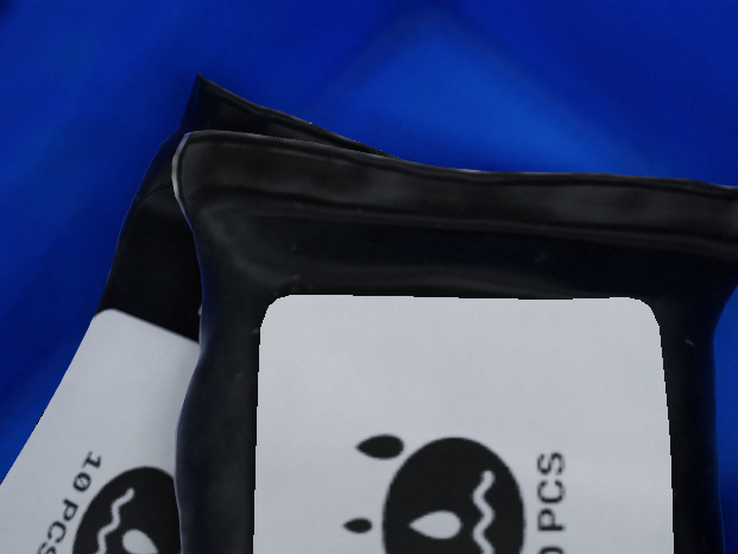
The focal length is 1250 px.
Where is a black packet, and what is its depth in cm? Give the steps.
Position in the image: (367, 408)
Opposite edges: (174, 445), (717, 445)
Size in the image = 717 - 174 = 543 px
Actual size ≈ 7.5 cm
Depth = focal length × actual size / size in the image = 1250 × 7.5 / 543 = 17.3 cm
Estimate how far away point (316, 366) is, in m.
0.17
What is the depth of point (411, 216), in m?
0.19
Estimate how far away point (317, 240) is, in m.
0.18
